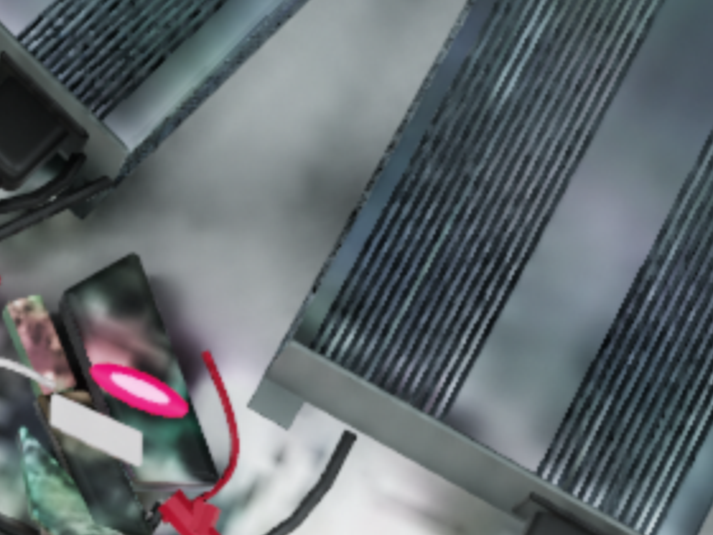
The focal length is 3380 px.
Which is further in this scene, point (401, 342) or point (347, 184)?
point (347, 184)

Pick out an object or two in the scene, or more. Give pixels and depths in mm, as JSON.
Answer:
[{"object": "power supply", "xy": [490, 281], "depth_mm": 943}, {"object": "electronics", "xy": [146, 436], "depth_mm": 944}]

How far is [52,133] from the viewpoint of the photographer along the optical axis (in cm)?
94.1

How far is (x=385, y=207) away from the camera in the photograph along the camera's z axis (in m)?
0.94

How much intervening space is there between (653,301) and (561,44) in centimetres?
7.8

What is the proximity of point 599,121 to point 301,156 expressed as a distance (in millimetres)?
91

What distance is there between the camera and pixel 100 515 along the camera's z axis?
943 mm

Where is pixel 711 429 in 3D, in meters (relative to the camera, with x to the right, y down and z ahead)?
(0.099, 0.045, 0.943)

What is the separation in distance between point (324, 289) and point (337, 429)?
0.06 m

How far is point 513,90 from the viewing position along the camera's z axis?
957 millimetres

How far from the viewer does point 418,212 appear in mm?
941

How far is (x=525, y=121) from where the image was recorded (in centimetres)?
95.4

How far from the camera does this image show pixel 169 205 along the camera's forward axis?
981 millimetres

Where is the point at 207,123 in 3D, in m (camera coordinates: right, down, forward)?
(-0.044, -0.042, 0.988)

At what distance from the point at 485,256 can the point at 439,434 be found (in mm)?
52

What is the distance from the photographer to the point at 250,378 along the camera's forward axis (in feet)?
3.19
